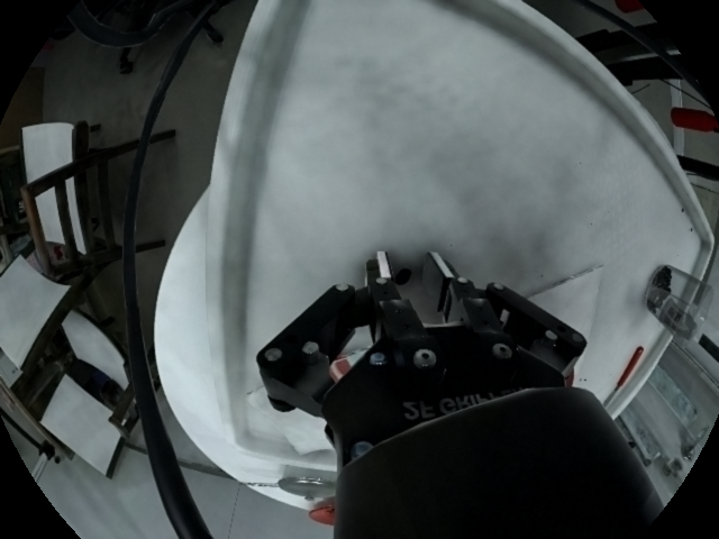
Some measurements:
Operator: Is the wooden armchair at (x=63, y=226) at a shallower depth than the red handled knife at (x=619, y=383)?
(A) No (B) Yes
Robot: (A) No
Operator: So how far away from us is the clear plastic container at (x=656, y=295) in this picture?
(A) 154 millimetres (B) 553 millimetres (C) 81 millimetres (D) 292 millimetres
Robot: (A) 154 millimetres
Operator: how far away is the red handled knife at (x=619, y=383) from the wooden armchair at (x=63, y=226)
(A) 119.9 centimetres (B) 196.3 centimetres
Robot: (A) 119.9 centimetres
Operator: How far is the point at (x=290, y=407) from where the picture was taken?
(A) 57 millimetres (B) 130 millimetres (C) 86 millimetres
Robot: (C) 86 millimetres
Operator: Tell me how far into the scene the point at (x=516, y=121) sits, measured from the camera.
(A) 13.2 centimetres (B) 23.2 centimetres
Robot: (A) 13.2 centimetres
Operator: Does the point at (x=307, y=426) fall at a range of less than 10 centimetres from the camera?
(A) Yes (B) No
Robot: (B) No
